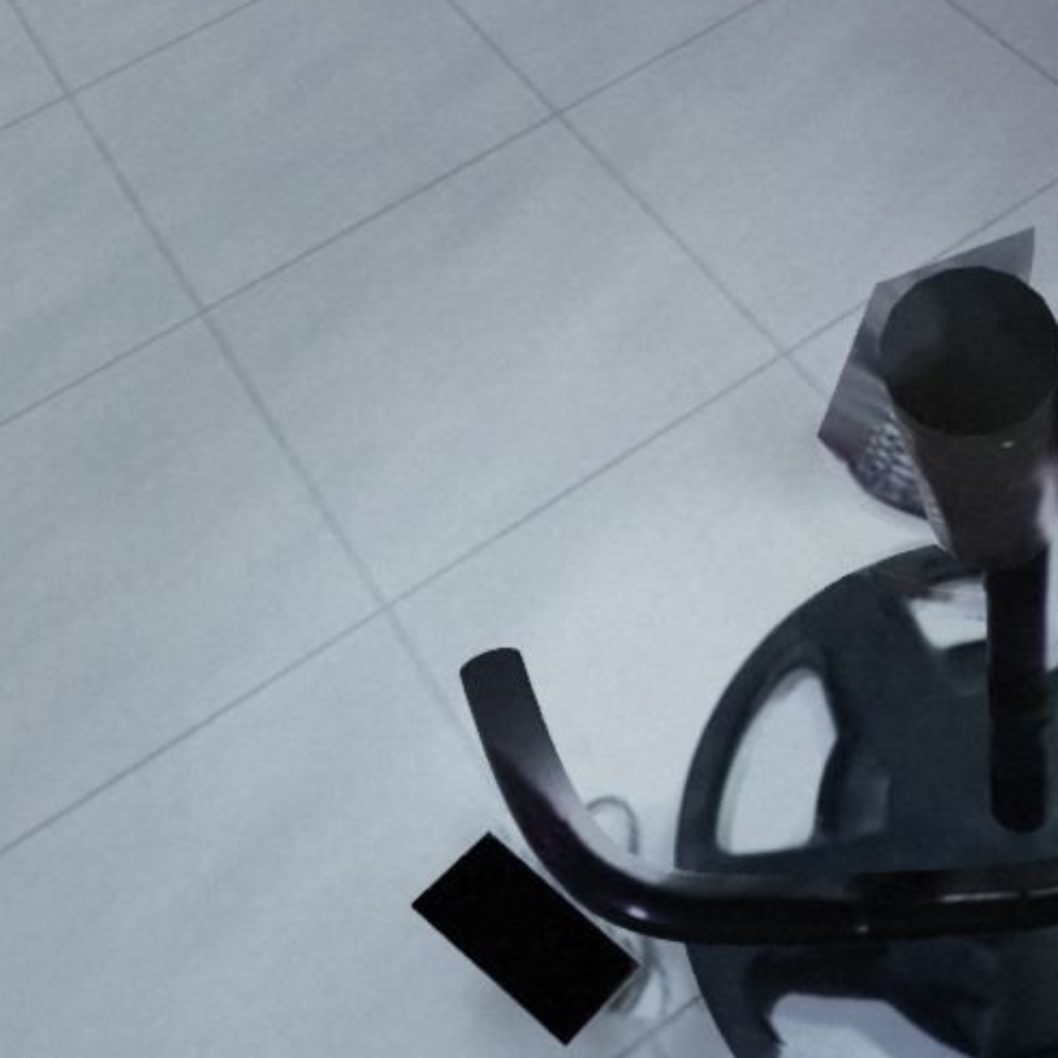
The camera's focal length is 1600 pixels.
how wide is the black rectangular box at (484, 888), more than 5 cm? yep
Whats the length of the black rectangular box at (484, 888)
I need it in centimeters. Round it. around 14 cm
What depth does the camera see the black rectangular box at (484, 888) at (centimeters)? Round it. around 108 cm
